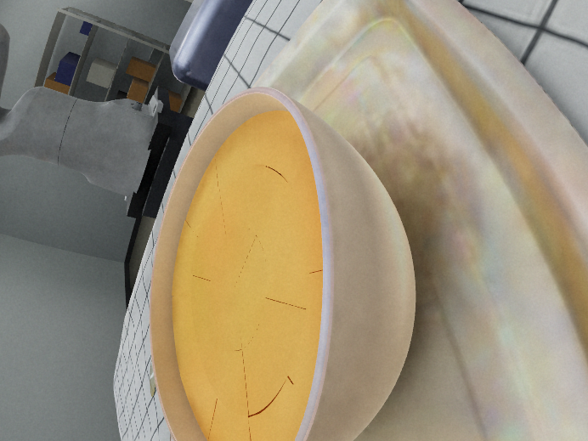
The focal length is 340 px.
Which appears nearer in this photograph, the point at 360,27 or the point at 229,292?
the point at 229,292

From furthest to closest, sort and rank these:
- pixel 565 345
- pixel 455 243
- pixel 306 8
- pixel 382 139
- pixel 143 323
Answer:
pixel 143 323 > pixel 306 8 > pixel 382 139 > pixel 455 243 > pixel 565 345

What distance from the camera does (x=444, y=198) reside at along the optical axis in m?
0.096

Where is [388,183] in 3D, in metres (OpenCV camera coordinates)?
(0.033, -0.013, 0.116)

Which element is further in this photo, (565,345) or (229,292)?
(229,292)

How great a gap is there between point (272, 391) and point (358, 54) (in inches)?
5.54

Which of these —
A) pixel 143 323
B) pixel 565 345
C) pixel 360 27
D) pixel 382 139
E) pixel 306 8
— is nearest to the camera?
pixel 565 345

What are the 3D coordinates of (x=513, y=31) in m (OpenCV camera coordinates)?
(0.070, -0.061, 0.082)

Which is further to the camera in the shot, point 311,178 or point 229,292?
point 229,292

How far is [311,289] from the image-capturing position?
71 mm

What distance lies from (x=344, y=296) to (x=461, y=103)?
0.259ft

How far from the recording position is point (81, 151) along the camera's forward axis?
438mm

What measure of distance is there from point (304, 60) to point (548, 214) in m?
0.142

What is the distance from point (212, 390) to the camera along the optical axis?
4.10 inches

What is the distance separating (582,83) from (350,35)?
113 millimetres

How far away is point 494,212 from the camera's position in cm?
8.2

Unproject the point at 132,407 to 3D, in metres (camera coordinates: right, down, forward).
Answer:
(-0.254, 0.286, 0.435)

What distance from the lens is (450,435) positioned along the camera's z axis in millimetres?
79

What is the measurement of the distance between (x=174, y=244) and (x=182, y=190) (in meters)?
0.024

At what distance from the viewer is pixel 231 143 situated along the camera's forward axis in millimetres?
118

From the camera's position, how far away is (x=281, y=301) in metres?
0.080

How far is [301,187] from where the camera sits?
82 millimetres

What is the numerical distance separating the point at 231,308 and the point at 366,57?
0.118 m
